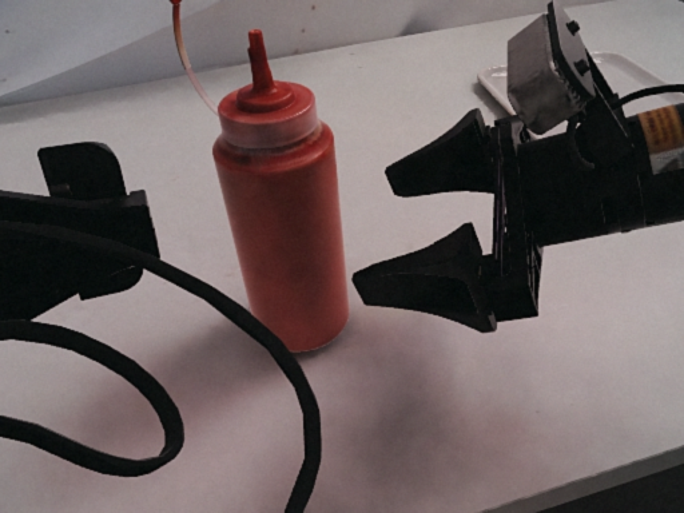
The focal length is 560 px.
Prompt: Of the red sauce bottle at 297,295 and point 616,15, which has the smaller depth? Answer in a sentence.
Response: In the depth comparison of the red sauce bottle at 297,295 and point 616,15, the closer one is the red sauce bottle at 297,295.

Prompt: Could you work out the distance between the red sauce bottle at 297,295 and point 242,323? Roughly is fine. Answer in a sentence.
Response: The red sauce bottle at 297,295 and point 242,323 sit about 0.25 m from each other.

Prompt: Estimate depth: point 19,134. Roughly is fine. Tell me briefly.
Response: The scene depth at point 19,134 is 0.69 m.

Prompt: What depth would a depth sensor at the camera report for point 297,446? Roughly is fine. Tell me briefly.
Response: Point 297,446 sits 0.34 m from the camera.

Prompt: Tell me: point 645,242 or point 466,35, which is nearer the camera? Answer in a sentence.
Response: Checking point 645,242 against point 466,35, the one with less depth is point 645,242.

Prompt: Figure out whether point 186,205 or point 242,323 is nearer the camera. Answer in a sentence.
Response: In this photo, of point 242,323 and point 186,205, the one closer to the camera is point 242,323.

